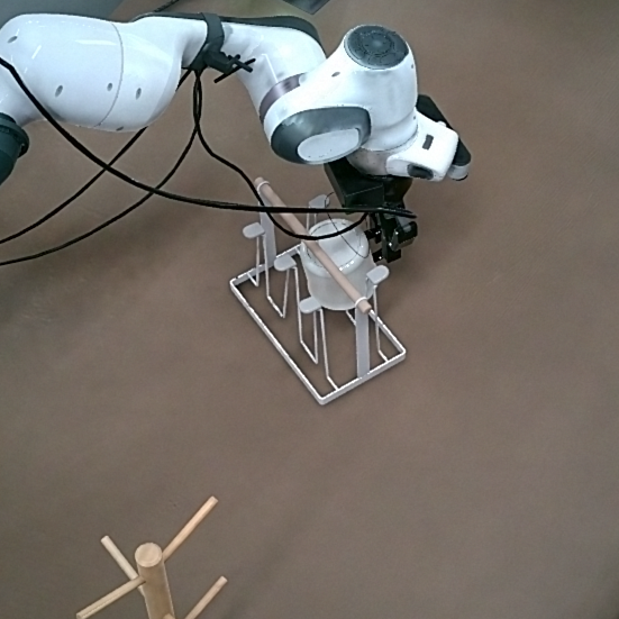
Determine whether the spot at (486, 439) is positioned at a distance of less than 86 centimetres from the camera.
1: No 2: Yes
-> 1
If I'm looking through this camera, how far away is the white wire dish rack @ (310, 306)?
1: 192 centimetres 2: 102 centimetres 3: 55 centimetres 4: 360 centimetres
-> 1
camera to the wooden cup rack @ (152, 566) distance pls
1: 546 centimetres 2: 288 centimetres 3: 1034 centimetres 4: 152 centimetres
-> 4
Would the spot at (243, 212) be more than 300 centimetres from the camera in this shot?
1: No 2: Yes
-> 1
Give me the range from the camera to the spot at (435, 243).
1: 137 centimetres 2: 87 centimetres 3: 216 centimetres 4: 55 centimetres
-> 3
